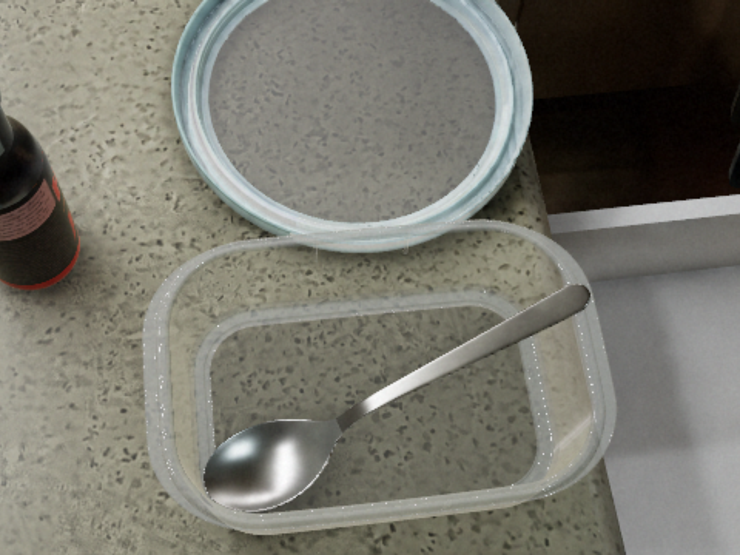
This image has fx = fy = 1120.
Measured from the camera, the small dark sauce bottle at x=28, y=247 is 0.50 meters away.
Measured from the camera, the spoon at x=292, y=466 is 0.51 meters away.
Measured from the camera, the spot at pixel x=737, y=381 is 0.68 meters away.
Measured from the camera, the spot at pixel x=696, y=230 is 0.65 meters away.
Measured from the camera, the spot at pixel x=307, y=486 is 0.50 meters away.
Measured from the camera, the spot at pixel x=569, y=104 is 1.64 meters away.
